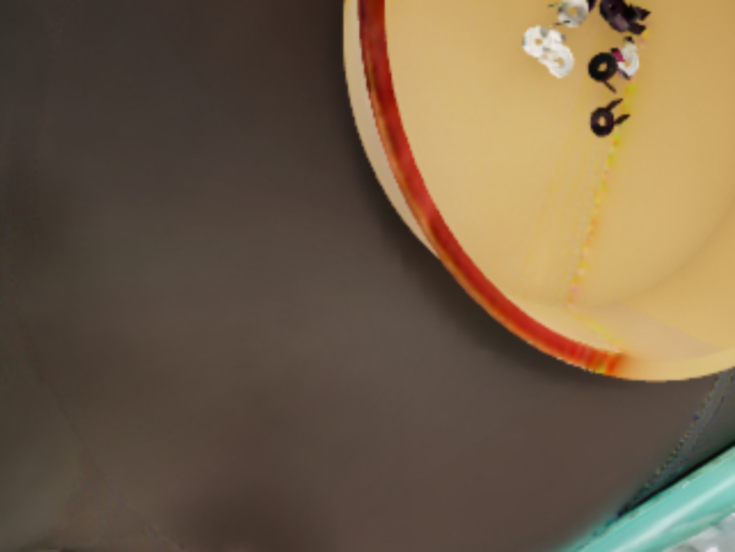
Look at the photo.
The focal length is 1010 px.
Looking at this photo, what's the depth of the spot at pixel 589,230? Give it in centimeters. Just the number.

35.2

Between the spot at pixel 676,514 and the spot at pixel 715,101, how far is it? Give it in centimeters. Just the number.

14.9

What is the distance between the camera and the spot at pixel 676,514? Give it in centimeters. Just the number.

36.2

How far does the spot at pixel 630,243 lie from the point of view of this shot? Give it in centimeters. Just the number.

36.0

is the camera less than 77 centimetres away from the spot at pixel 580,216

Yes

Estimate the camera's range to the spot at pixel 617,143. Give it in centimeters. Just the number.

35.5

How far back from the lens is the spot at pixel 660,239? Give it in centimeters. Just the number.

36.5

